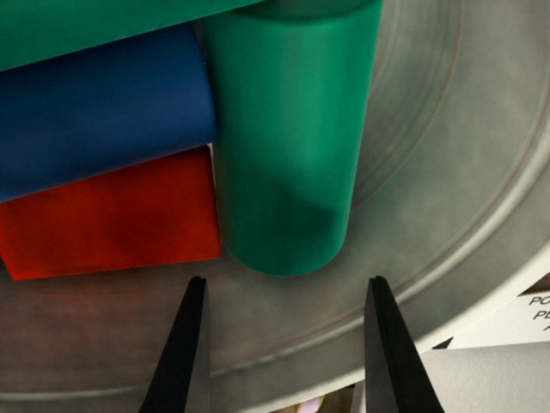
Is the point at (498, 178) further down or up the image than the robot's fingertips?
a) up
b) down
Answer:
a
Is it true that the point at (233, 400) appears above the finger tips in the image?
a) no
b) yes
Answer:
a
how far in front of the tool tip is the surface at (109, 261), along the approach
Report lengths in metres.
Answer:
0.017 metres
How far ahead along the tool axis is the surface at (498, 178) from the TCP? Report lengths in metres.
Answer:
0.008 metres
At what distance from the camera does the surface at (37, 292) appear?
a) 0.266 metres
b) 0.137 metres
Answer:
b
